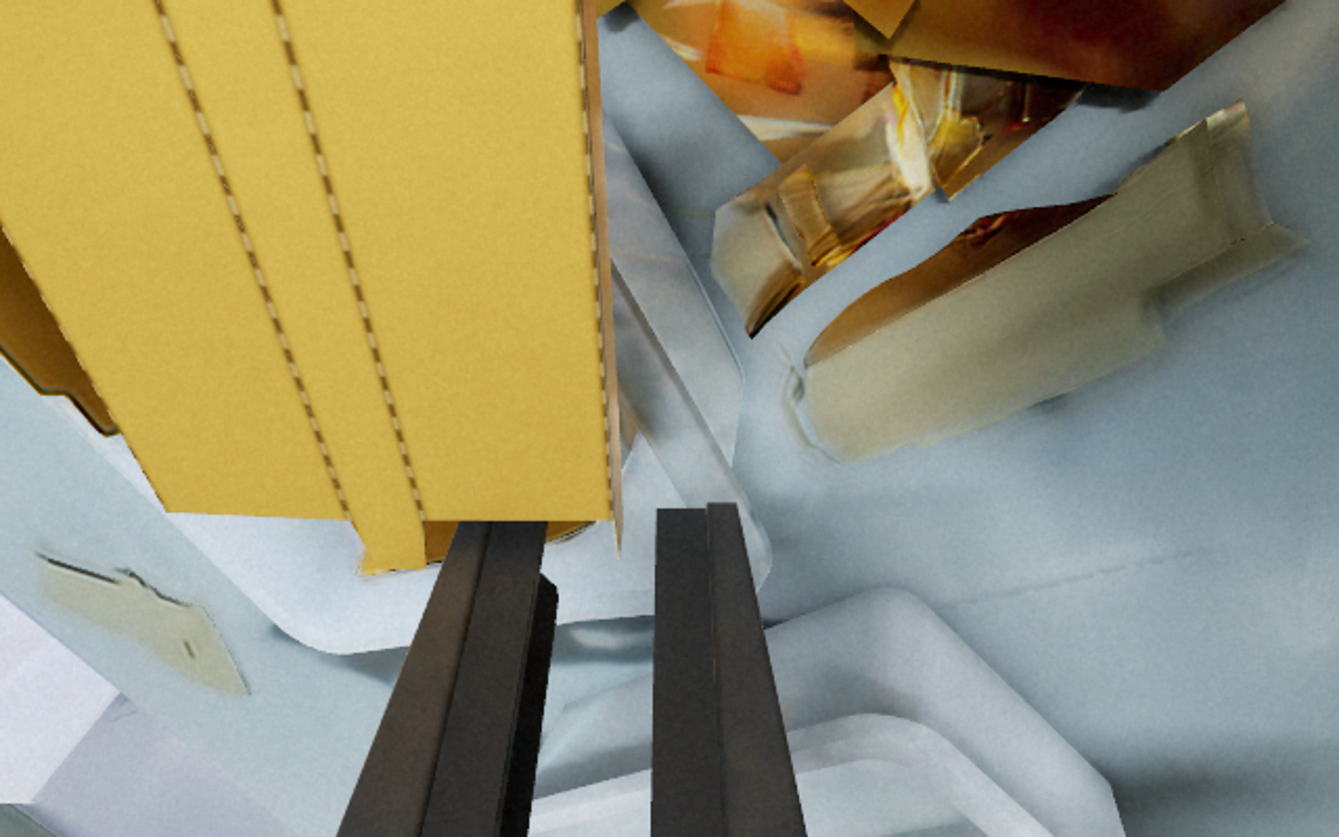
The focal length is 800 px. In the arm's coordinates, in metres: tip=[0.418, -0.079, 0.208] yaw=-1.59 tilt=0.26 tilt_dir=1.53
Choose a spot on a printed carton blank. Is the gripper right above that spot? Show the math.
Printed carton blank: at (779, 235)
Spot straight below the gripper: (779, 157)
Gap right in the image ≈ 0.002 m
Gap up in the image ≈ -0.026 m
Image right, in the arm's axes = (cos(yaw), sin(yaw)) = (cos(-1.59), sin(-1.59)) = (-0.019, -1.000)
Image up, in the arm's axes = (-sin(yaw), cos(yaw)) = (1.000, -0.019)
Move = gap right × image right + gap up × image up = 0.002 × (-0.019, -1.000) + (-0.026) × (1.000, -0.019) = (-0.026, -0.002) m
New position = tip + move = (0.418, -0.079) + (-0.026, -0.002) = (0.392, -0.081) m
Distance to move = √((-0.026)² + (-0.002)²) = 0.026 m
Lined up (within 0.02 m)? 0.026 ≥ 0.02, so no
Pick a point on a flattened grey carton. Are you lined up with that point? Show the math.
Flattened grey carton: at (1030, 329)
Spot straight below the gripper: (779, 157)
Gap right in the image ≈ 0.085 m
Gap up in the image ≈ -0.038 m
Image right, in the arm's axes = (cos(yaw), sin(yaw)) = (cos(-1.59), sin(-1.59)) = (-0.019, -1.000)
Image up, in the arm's axes = (-sin(yaw), cos(yaw)) = (1.000, -0.019)
Move = gap right × image right + gap up × image up = 0.085 × (-0.019, -1.000) + (-0.038) × (1.000, -0.019) = (-0.040, -0.084) m
New position = tip + move = (0.418, -0.079) + (-0.040, -0.084) = (0.378, -0.163) m
Distance to move = √((-0.040)² + (-0.084)²) = 0.093 m
Lined up (within 0.02 m)? 0.093 ≥ 0.02, so no
